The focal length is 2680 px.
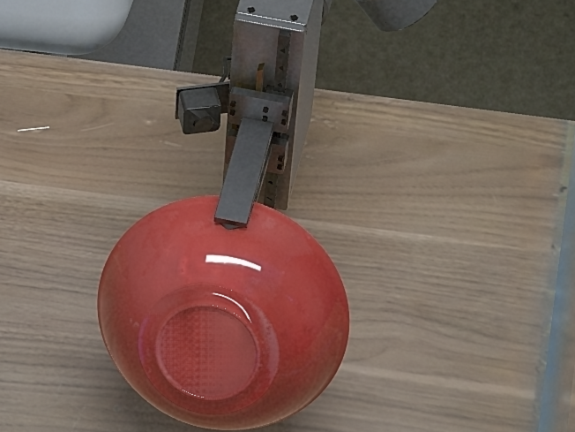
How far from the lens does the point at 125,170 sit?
1.817 metres

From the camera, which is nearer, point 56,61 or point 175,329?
point 175,329

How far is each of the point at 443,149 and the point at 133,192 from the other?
0.214 metres

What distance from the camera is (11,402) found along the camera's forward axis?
1.718 meters

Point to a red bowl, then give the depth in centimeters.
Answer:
[212, 291], 160.0 centimeters

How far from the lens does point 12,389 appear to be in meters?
1.724

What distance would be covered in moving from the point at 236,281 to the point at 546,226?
290 millimetres

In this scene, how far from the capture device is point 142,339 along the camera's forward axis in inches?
63.75

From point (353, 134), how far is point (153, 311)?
0.284m

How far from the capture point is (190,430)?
67.39 inches

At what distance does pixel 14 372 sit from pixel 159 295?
16.6cm

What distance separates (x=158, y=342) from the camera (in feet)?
5.296

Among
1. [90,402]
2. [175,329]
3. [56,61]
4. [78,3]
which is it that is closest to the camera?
[175,329]

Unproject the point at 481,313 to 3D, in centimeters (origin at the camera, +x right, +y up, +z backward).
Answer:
(12.8, -6.4, -176.6)

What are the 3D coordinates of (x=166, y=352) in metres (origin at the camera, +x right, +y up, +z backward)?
(-0.073, -0.082, -1.617)

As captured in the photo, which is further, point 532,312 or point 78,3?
point 78,3

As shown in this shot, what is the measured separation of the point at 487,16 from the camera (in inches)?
117.58

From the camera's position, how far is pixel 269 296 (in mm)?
1603
